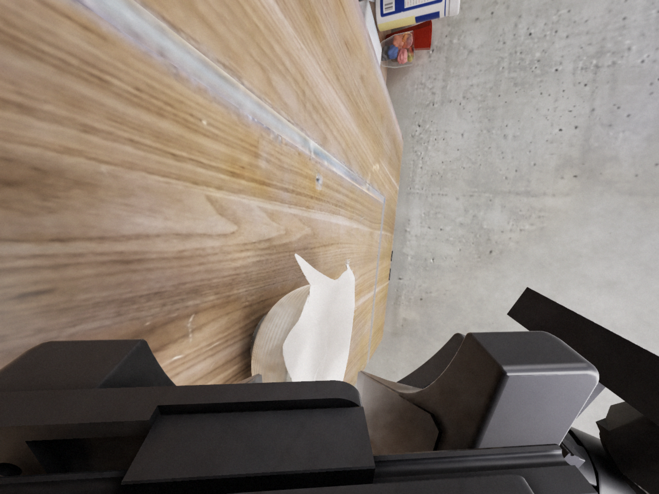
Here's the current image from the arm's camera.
**Ranking the white cloth located at (323, 334) and the point at (443, 32) by distance from the camera, which comes out farther?**
the point at (443, 32)

**distance the white cloth located at (323, 334) and the point at (600, 96)**
104.3 centimeters

**What's the depth of the point at (74, 241) in this frame?**
11.6 centimeters

**Guess how far the point at (131, 335) is from the lens.**
14.3 centimeters

